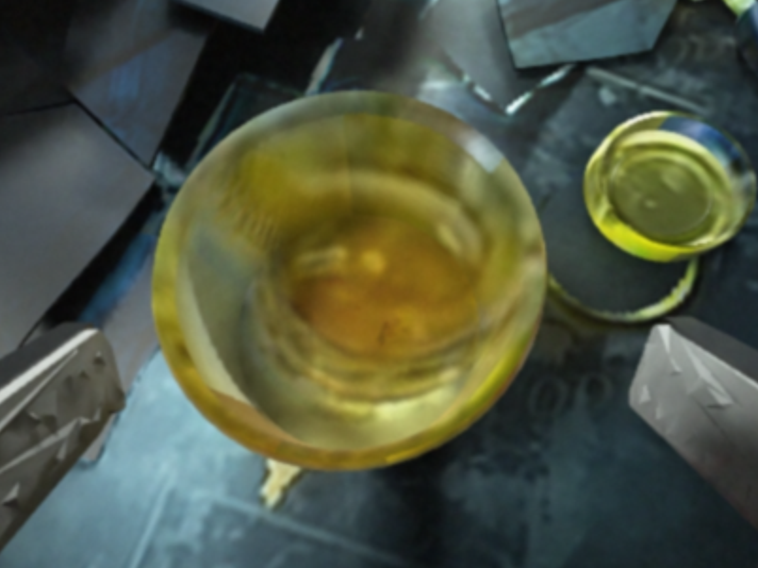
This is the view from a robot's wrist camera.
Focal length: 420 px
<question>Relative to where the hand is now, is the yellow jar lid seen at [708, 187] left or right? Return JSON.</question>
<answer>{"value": "right"}</answer>
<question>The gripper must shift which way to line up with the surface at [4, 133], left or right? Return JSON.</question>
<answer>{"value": "left"}</answer>
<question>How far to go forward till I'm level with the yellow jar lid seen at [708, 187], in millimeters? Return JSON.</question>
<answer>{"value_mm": 116}</answer>
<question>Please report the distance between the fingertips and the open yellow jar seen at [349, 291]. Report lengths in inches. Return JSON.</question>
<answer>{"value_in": 1.3}</answer>
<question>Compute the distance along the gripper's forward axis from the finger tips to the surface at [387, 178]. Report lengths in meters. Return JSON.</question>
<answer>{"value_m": 0.035}</answer>
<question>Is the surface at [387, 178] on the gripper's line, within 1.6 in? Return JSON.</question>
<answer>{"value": true}</answer>
